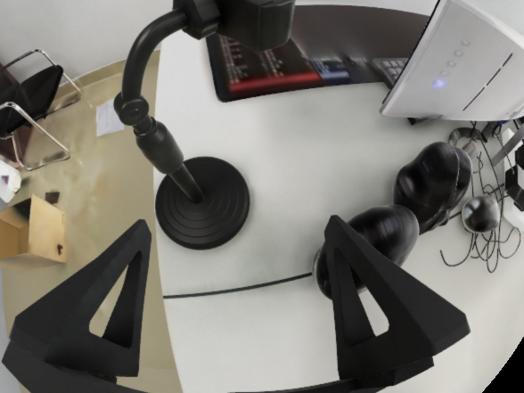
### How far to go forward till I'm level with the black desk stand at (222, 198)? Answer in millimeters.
106 millimeters

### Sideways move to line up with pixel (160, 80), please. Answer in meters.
0.137 meters to the left

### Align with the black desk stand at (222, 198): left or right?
left

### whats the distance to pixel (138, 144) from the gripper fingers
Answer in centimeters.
7.8 centimeters

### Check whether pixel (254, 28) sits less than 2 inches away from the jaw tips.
no

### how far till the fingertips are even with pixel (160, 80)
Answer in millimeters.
319 millimeters

